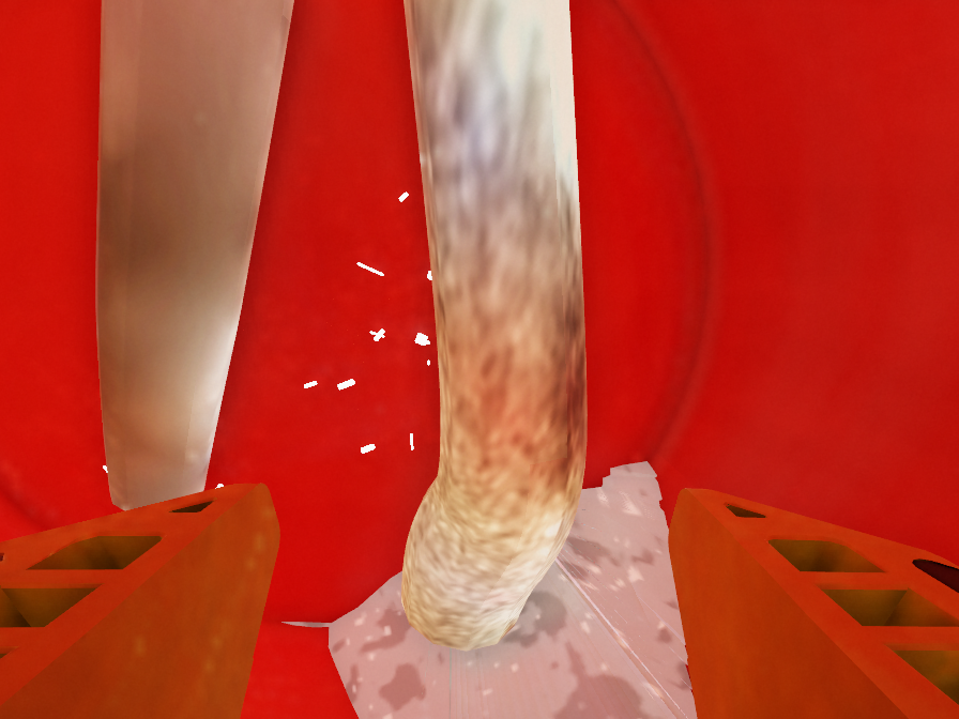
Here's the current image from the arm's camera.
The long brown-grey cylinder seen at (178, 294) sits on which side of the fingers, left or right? left
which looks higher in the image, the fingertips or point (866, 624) the fingertips
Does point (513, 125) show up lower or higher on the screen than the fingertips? higher
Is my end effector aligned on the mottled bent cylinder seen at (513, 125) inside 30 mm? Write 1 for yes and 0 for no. 0
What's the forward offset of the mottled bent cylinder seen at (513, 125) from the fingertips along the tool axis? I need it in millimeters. 45 mm
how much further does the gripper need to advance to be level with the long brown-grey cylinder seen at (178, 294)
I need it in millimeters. 35 mm
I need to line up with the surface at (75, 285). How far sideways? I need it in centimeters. 10.0 cm left
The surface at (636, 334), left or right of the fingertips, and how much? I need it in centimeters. 4.7 cm right
